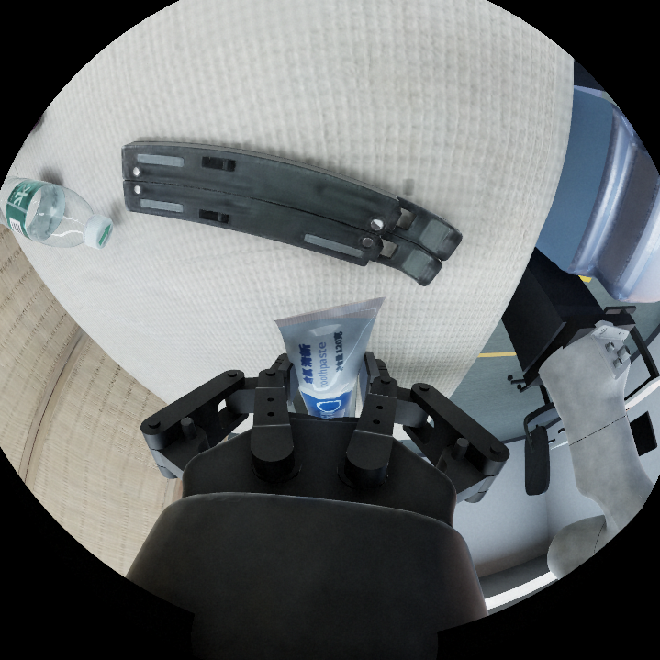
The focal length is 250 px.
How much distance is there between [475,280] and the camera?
204 mm

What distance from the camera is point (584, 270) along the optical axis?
21.6 cm

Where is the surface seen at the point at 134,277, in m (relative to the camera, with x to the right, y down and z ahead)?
(-0.234, -0.061, 0.227)

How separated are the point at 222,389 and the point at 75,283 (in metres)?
0.38

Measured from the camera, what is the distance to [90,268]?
21.3 centimetres

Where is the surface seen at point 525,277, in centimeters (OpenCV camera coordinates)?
(34.2, -9.0, 33.2)

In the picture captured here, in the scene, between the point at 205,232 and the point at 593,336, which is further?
the point at 593,336

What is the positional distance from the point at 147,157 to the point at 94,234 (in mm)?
87

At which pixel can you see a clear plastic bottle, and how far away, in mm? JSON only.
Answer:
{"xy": [75, 212], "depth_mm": 117}

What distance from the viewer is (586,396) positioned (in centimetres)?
20.2

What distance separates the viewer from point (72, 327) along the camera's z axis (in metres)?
0.46

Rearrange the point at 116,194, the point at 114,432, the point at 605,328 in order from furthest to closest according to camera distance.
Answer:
the point at 114,432, the point at 605,328, the point at 116,194

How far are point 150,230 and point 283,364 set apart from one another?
19.5 cm

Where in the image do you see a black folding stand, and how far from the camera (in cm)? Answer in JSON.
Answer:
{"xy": [250, 184], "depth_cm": 13.9}

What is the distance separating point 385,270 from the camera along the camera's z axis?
21.0 cm

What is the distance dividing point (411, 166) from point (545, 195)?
0.12 metres

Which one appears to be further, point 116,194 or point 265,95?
point 116,194

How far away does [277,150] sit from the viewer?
134 mm

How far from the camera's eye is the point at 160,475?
570 mm
